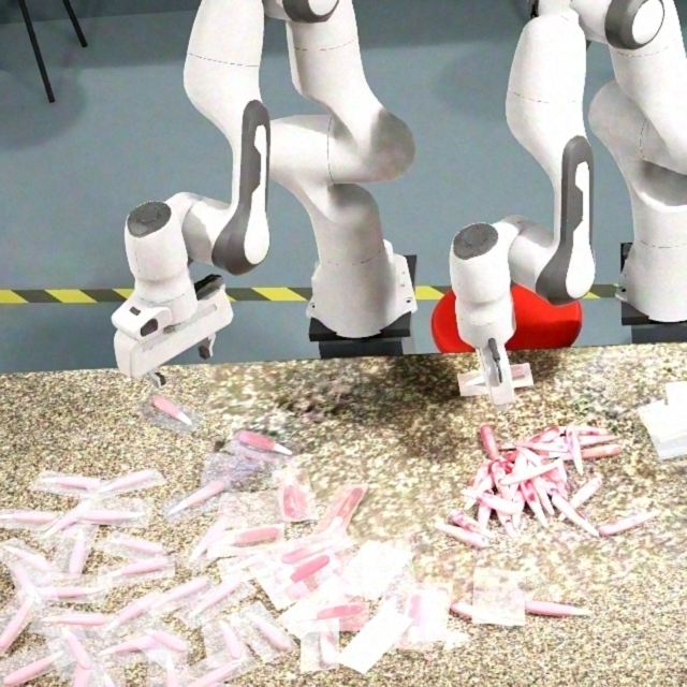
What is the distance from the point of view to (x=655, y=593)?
11.454 feet

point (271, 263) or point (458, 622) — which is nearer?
point (458, 622)

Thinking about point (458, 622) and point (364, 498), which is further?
point (364, 498)

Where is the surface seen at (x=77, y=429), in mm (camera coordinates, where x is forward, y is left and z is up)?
(3953, 434, -141)

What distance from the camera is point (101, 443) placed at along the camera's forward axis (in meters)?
3.92

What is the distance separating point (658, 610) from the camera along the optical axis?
3464mm

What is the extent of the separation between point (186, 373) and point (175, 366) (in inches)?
1.09

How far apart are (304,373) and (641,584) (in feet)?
2.47

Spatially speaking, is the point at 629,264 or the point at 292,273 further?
the point at 292,273

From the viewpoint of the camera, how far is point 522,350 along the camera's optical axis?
395.8 cm

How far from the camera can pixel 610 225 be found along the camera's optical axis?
5.44 m

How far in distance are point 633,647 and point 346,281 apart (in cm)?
87.1

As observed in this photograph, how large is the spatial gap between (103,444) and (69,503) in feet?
0.46

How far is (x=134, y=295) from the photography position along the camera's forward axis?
3.67 m

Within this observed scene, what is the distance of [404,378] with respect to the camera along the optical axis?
3.94m

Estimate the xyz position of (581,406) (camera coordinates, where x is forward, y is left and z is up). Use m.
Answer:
(3.831, -0.376, -0.099)

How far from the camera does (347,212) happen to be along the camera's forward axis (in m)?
3.90

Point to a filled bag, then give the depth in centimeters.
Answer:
(156,411), 394.2 centimeters
